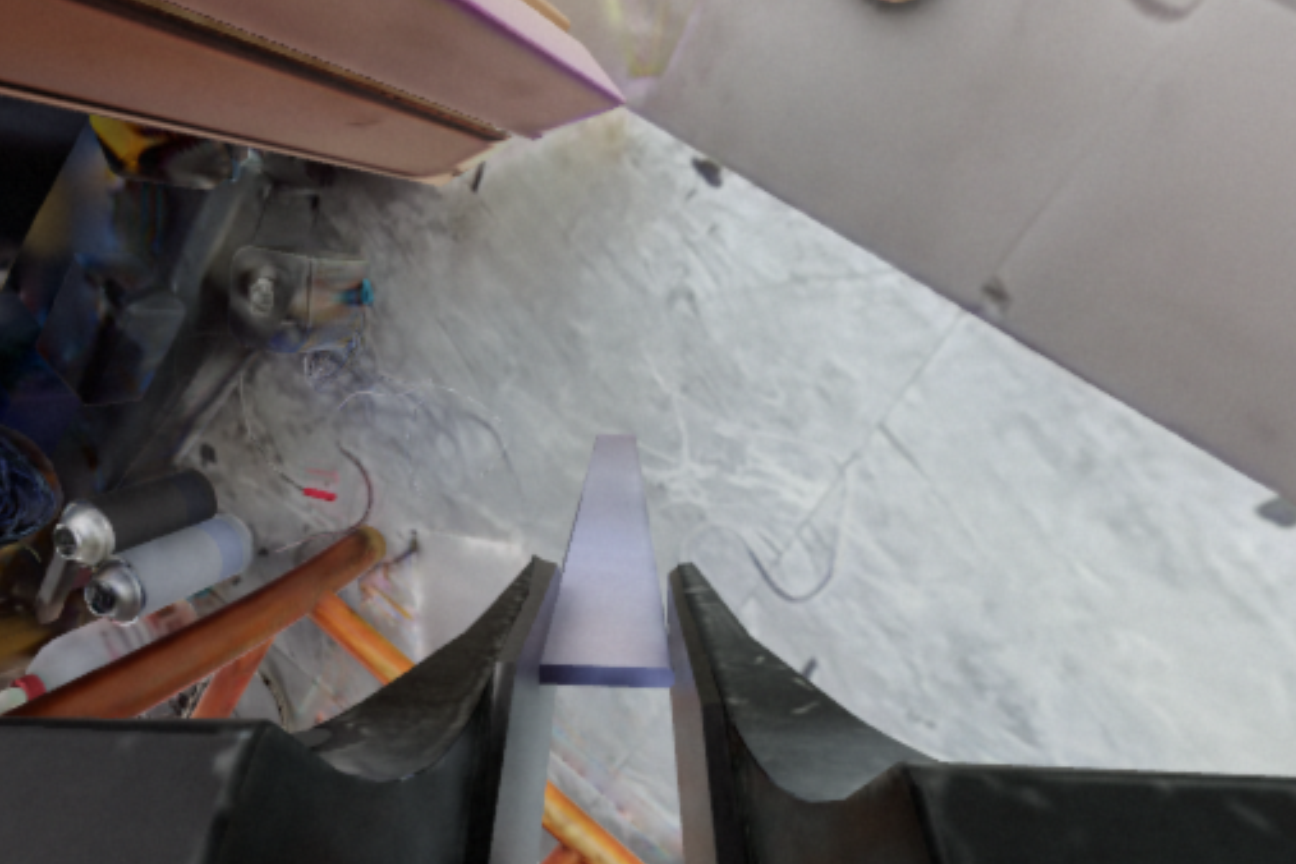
the light grey spray can seen at 223,538_width: 0.058 meters.
depth at the light grey spray can seen at 223,538: 0.769 meters.
Euclidean the metal ruler seen at 594,635–the black spray can seen at 152,517: 0.719 meters.
